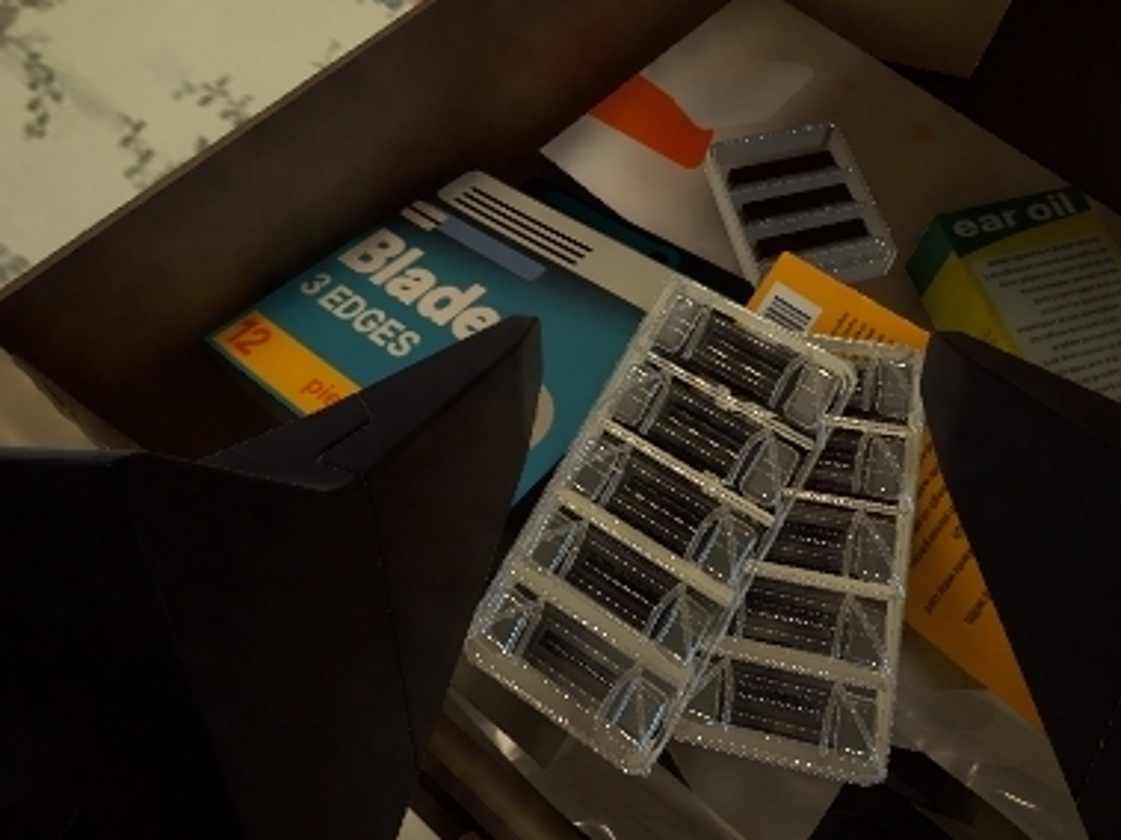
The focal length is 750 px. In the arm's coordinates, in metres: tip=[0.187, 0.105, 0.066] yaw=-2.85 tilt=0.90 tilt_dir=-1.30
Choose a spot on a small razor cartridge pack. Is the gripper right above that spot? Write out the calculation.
Small razor cartridge pack: at (805, 214)
Spot straight below the gripper: (715, 410)
Offset right in the picture ≈ 0.031 m
Offset up in the picture ≈ 0.080 m
Picture right, in the arm's axes = (cos(yaw), sin(yaw)) = (cos(-2.85), sin(-2.85)) = (-0.958, -0.287)
Picture up, in the arm's axes = (-sin(yaw), cos(yaw)) = (0.287, -0.958)
Move = offset right * picture right + offset up * picture up = 0.031 * (-0.958, -0.287) + 0.080 * (0.287, -0.958) = (-0.007, -0.086) m
New position = tip + move = (0.187, 0.105) + (-0.007, -0.086) = (0.180, 0.019) m
Distance to move = sqrt((-0.007)^2 + (-0.086)^2) = 0.086 m
Lined up (within 0.02 m)? 0.086 >= 0.02, so no
